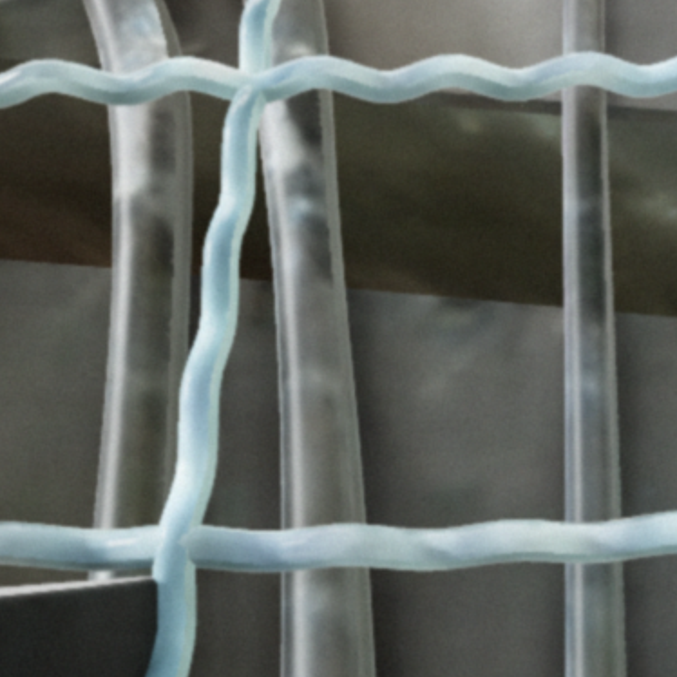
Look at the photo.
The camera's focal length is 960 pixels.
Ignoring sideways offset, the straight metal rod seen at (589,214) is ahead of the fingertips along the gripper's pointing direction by one hundred forty-nine millimetres.
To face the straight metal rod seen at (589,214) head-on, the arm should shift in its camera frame up.
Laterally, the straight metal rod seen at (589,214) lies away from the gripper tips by twenty-five millimetres right.
